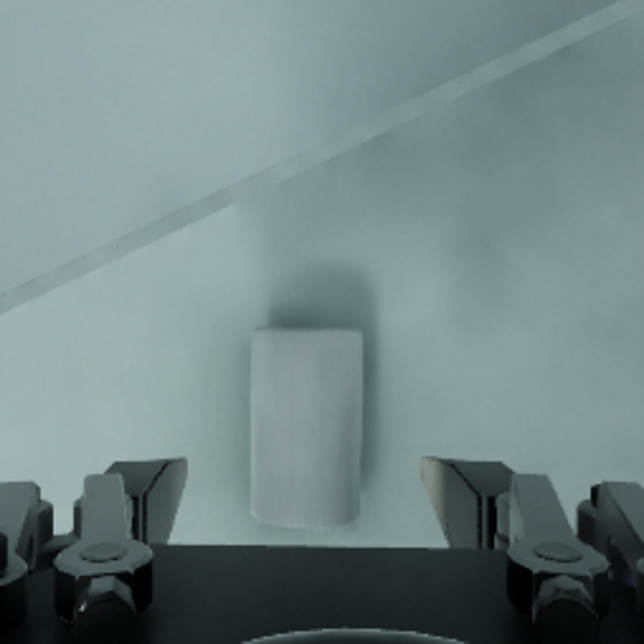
Q: I'm curious how wide the small white cylinder is.
A: 3.6 centimeters.
Q: Checking: how far is the small white cylinder from my camera right now?
A: 22.0 centimeters.
Q: How long is the small white cylinder in reality?
A: 6.1 centimeters.
